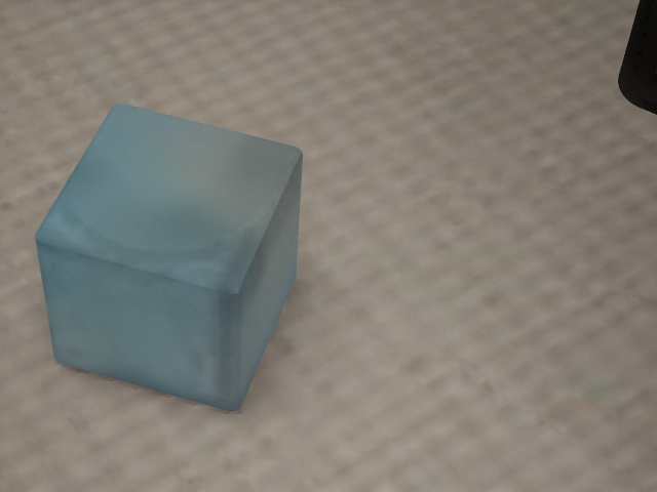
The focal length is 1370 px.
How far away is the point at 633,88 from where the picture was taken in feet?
0.799

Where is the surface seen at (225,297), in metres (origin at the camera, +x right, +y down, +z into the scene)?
(-0.024, 0.012, 0.316)

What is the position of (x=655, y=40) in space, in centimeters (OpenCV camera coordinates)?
(5.5, -3.5, 23.3)

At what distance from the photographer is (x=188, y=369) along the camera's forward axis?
0.341 m

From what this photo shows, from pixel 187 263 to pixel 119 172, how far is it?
34 millimetres

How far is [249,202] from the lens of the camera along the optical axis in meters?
0.331

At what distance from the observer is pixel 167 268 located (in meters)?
0.316

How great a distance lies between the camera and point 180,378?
345 mm

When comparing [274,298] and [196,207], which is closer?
[196,207]

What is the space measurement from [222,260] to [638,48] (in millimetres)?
115

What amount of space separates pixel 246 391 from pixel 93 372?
0.040m

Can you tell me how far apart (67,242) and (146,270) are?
2.0cm

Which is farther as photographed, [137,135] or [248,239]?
[137,135]

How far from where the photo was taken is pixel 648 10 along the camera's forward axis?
0.239 meters

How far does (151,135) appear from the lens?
13.56 inches

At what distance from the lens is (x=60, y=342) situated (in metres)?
0.349
